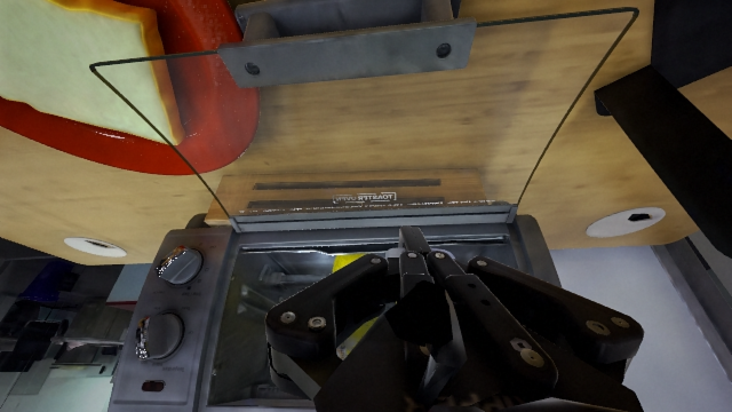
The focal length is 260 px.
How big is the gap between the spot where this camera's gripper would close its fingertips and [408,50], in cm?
10.9

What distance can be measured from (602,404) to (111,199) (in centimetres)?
51.5

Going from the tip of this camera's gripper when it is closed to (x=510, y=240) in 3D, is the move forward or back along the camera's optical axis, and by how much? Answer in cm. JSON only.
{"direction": "forward", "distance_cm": 7.4}

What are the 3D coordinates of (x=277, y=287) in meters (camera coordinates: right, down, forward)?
(-0.123, 0.114, 0.357)

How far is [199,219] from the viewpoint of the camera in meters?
0.302

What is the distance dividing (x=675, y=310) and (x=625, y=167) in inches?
14.12

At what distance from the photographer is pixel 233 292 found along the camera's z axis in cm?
25.9

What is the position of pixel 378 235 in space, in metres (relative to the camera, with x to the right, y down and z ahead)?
(0.012, 0.030, 0.261)

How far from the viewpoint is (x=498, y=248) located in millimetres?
275

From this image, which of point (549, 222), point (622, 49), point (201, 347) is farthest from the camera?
point (549, 222)

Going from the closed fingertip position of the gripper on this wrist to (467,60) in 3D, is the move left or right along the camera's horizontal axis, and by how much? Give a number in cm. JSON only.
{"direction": "right", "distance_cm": 2.5}

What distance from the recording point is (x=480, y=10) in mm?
167

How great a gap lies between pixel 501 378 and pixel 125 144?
343 millimetres

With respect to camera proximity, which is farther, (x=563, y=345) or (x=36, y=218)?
(x=36, y=218)

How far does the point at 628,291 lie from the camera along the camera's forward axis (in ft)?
1.525

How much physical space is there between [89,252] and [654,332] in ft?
3.460

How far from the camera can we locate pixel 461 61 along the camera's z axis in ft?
0.446

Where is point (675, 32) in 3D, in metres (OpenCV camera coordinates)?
(0.210, -0.118, 0.174)

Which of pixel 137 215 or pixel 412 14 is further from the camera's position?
pixel 137 215

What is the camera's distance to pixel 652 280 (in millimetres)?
467

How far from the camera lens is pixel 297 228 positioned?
26.9 centimetres

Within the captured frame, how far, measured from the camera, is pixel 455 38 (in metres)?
0.126

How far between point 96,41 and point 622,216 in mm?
599

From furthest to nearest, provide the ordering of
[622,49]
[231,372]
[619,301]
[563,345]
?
[619,301] > [231,372] > [622,49] > [563,345]

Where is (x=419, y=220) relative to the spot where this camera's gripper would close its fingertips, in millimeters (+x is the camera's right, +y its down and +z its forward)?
(24, -8, 83)

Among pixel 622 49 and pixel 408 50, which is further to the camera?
pixel 622 49

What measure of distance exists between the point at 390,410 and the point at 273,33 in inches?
7.38
